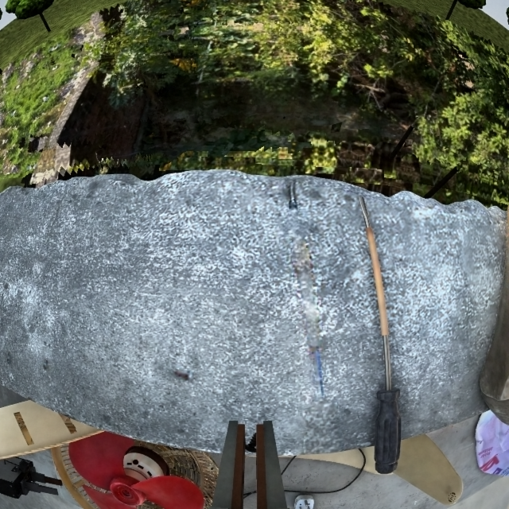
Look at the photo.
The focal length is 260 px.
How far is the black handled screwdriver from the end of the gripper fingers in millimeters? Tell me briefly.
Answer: 124mm.
